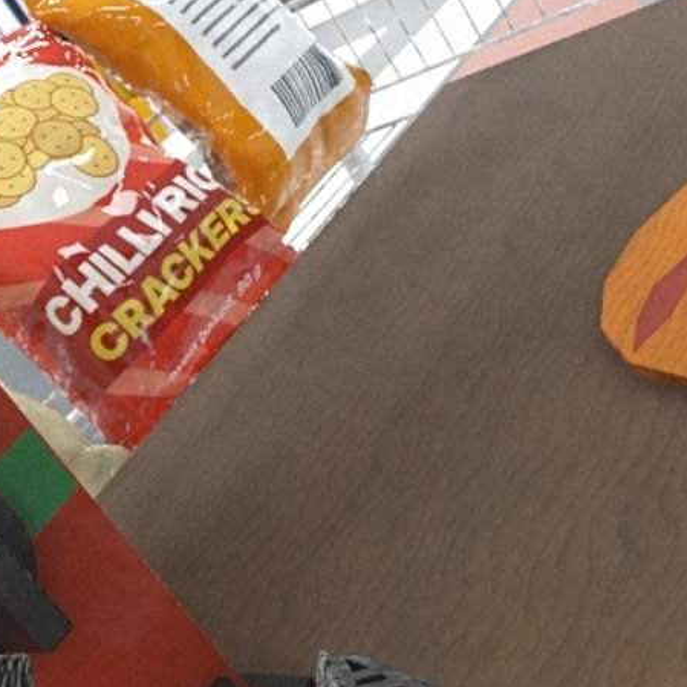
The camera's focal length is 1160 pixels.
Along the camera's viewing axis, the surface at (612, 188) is 46.0 cm out.
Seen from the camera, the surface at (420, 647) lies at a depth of 29.4 cm.
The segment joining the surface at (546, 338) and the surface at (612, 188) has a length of 9.9 cm.
